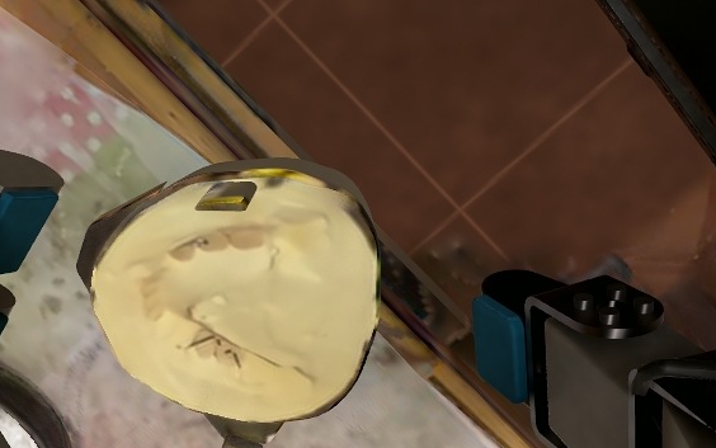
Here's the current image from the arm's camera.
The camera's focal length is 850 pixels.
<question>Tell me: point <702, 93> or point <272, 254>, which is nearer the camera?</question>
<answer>point <272, 254></answer>
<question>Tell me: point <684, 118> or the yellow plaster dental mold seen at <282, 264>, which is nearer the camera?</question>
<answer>the yellow plaster dental mold seen at <282, 264></answer>
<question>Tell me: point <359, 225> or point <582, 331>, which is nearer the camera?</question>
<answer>point <582, 331></answer>
